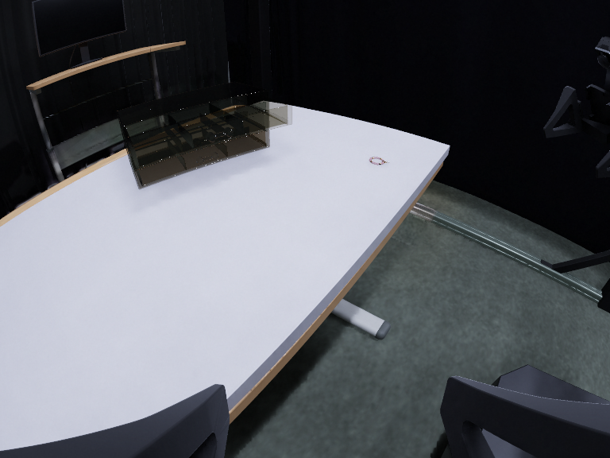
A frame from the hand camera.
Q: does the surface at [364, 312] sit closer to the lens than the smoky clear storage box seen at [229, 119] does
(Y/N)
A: N.
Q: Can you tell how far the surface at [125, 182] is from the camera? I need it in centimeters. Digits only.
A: 44.2
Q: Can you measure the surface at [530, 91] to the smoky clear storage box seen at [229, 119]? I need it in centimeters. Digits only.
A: 116.3
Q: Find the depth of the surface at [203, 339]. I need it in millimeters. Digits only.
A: 231
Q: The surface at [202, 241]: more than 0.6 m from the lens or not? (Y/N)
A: N.
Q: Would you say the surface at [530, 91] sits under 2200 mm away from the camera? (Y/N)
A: Y.
